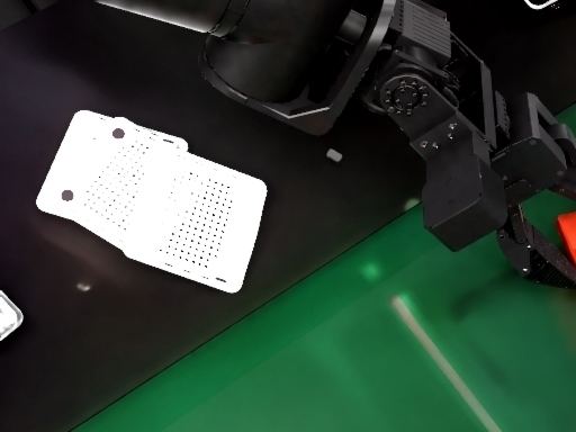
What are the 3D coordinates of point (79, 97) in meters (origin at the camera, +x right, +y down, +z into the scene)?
(-0.181, -0.103, 0.966)

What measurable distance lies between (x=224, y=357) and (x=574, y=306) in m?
0.295

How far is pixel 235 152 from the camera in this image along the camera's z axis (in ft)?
3.138

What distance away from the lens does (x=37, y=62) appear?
3.207 ft

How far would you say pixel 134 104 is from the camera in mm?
968

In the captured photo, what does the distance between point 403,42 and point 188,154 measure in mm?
246

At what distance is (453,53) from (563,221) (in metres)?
0.194

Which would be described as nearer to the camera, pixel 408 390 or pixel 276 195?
pixel 408 390

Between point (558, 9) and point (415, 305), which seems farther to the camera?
point (558, 9)

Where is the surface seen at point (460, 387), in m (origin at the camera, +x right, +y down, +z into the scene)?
(0.137, 0.136, 0.883)

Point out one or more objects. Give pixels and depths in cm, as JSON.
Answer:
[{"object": "white plastic cover", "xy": [173, 160], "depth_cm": 91.2}]

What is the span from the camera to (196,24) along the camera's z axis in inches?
28.10

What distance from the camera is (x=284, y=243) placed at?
3.025ft

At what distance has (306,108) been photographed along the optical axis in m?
0.767

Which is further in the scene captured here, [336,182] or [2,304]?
[336,182]

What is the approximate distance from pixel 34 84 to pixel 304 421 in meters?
0.375

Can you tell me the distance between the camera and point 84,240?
90.5cm

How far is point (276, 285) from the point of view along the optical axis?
90.4cm
